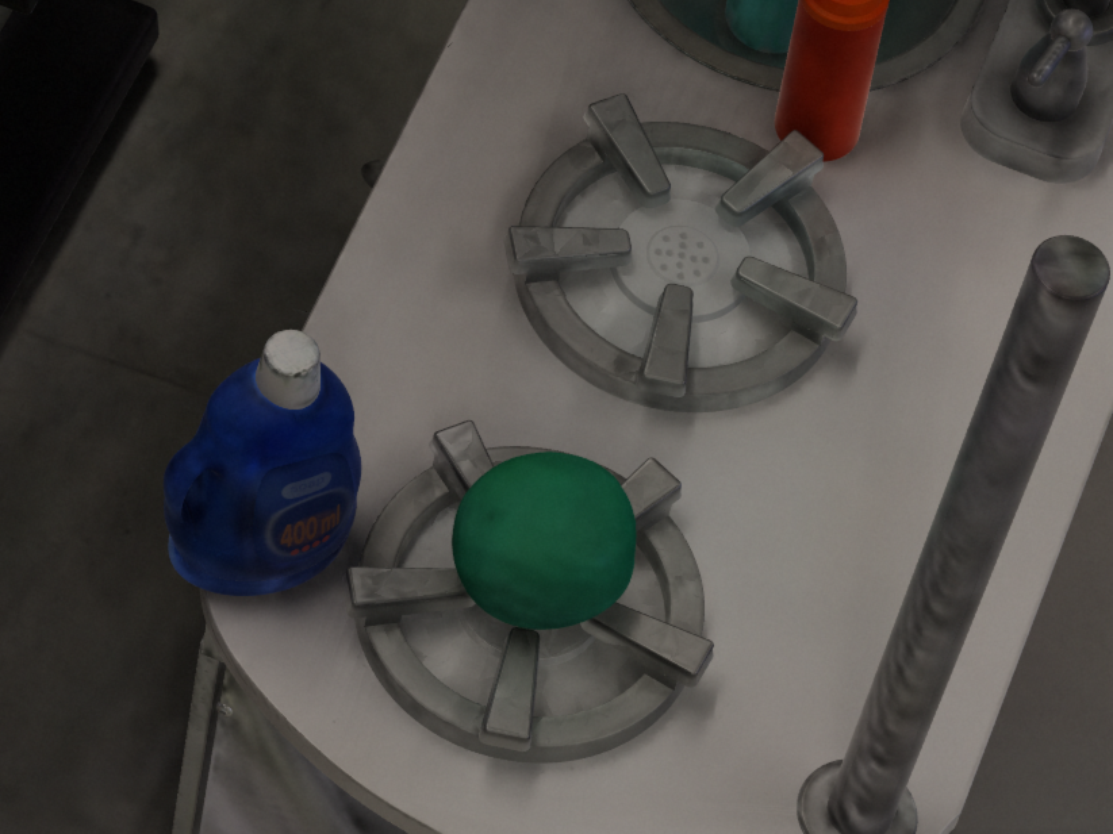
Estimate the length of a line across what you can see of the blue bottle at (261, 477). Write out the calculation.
Actual size ≈ 7.4 cm
Edges: (163, 477), (360, 477)
Apparent size = 360 - 163 = 197 px
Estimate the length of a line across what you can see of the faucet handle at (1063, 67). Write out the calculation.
Actual size ≈ 2.6 cm
Edges: (1026, 52), (1086, 77)
Apparent size = √((1086 - 1026)² + (77 - 52)²) = 65 px
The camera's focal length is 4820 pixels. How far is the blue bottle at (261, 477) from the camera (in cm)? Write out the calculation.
Distance = focal length · actual size / apparent size = 4820 · 7.4 / 197 = 181.1 cm
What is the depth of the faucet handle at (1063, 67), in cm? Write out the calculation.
Distance = focal length · actual size / apparent size = 4820 · 2.6 / 65 = 192.8 cm
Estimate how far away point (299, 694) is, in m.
1.77
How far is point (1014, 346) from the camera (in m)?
1.50
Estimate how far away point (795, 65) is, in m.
1.90
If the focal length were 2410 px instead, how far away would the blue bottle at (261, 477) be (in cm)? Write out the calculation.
Distance = focal length · actual size / apparent size = 2410 · 7.4 / 197 = 90.5 cm
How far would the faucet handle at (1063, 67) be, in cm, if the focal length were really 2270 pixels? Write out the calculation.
Distance = focal length · actual size / apparent size = 2270 · 2.6 / 65 = 90.8 cm
